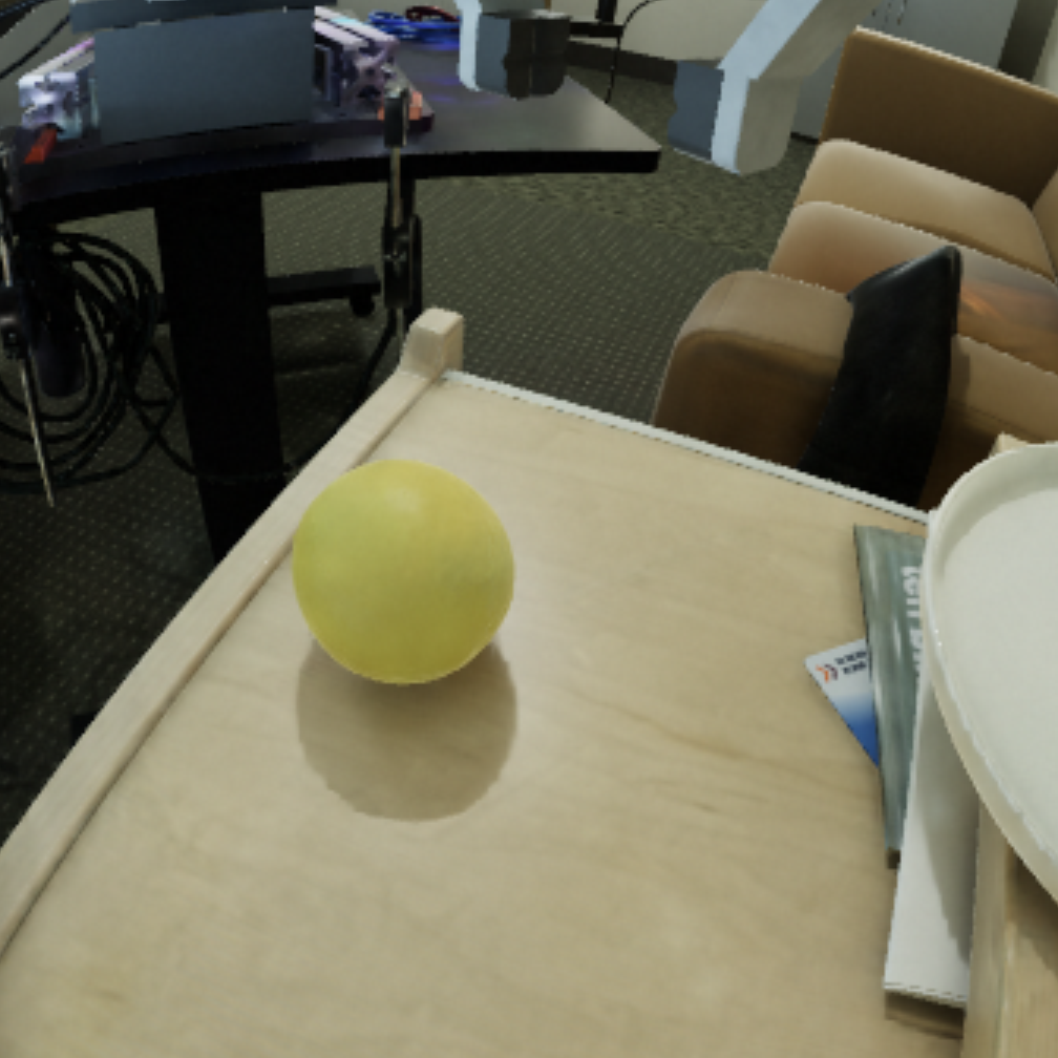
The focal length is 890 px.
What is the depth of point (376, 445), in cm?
35.8
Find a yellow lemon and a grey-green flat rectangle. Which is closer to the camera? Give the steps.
Yellow lemon: pixel (401, 552), depth: about 23.9 cm
Grey-green flat rectangle: pixel (892, 675), depth: about 30.6 cm
Compare the depths: 23.9 < 30.6
Answer: yellow lemon
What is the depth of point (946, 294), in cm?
44.4
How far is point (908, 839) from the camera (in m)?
0.255
